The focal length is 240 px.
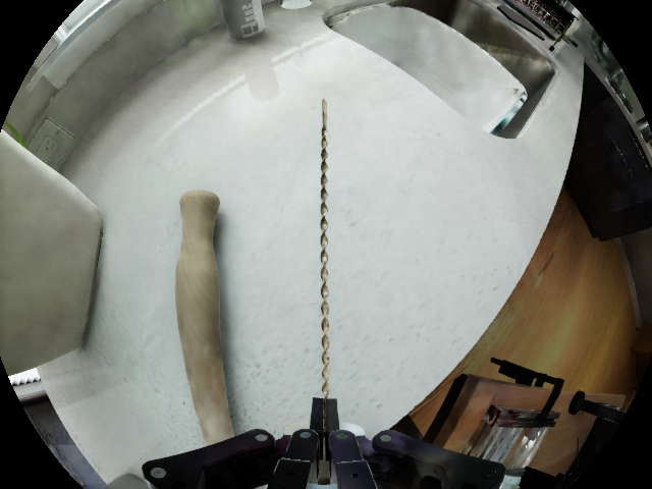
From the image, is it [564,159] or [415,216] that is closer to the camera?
[415,216]

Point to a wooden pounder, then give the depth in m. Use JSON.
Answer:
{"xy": [206, 377], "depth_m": 0.148}

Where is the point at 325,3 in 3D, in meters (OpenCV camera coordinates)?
(-0.001, -0.463, 0.288)

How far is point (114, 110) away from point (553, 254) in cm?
218.2

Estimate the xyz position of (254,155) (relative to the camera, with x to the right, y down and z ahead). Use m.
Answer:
(-0.072, -0.089, 0.219)

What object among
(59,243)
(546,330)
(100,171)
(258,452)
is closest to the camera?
(258,452)

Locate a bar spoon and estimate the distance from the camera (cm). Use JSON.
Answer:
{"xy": [324, 340], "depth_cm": 13.0}

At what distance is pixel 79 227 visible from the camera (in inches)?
6.31

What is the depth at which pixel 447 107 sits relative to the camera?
236 mm

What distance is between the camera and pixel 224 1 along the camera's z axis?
18.1cm

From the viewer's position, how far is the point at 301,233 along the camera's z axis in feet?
0.672

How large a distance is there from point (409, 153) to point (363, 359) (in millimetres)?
202

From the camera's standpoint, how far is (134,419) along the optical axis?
0.163 m

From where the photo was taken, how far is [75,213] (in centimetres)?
15.2

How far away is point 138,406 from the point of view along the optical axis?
167 mm

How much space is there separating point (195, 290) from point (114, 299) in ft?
0.491

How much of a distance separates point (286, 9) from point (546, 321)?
1.980 m

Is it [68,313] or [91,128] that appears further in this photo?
[91,128]

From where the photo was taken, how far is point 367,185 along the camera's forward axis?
0.213m
